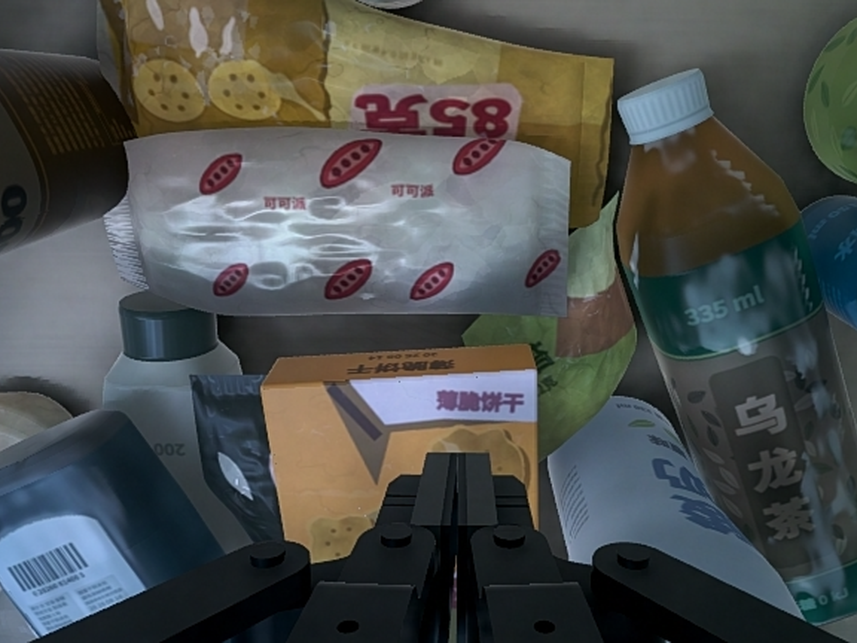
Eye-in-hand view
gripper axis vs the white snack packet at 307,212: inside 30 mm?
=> no
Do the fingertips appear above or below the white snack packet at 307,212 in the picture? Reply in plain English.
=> The fingertips appear below the white snack packet at 307,212 in the picture.
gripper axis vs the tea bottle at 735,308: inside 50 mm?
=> no
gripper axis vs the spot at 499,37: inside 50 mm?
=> no
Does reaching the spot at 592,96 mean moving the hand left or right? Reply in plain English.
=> For alignment with the spot at 592,96, the direction of travel is right.
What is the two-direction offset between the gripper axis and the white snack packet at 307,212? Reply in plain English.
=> In the tool frame, pointing the fingers straight at the white snack packet at 307,212 calls for a shift of 50 mm to the left and 58 mm up.
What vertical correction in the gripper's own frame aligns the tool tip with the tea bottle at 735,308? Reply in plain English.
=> The gripper's vertical error to the tea bottle at 735,308, expressed in its own frame, is 26 mm up.
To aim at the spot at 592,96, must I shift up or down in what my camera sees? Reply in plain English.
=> From the wrist cam's viewpoint, getting the tool on the spot at 592,96 means going up.
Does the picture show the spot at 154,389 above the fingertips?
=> Yes.
